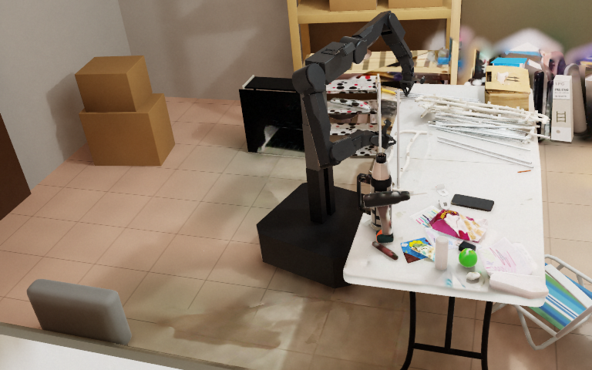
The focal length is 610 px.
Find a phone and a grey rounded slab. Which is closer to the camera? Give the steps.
Phone: at (486, 203), depth ~ 264.4 cm
Grey rounded slab: at (110, 297), depth ~ 296.7 cm
Compare the depths: 264.4 < 296.7
Closer: phone
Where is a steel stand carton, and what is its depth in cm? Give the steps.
Location: (565, 126)
Endpoints: (562, 74), (562, 141)
Apparent span = 141 - 74 = 67 px
Actual span ~ 48.0 cm
Distance = focal length * actual span / apparent span = 610 * 48.0 / 67 = 437.0 cm
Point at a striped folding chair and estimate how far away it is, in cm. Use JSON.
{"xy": [561, 305], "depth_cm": 280.0}
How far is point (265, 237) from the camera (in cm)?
342.1
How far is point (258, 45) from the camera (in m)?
5.197
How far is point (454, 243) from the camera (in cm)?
245.3
